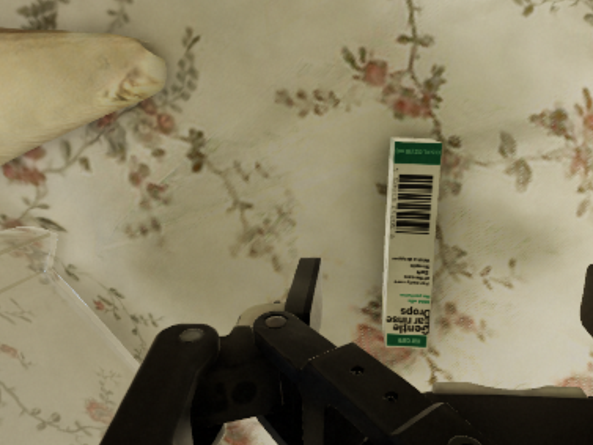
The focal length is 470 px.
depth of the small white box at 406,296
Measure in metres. 0.23 metres
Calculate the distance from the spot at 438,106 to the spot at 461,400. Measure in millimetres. 178 millimetres
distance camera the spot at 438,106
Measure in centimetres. 23 centimetres
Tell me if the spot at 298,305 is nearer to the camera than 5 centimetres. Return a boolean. False
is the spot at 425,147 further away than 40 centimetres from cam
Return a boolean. False
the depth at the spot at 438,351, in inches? 11 inches
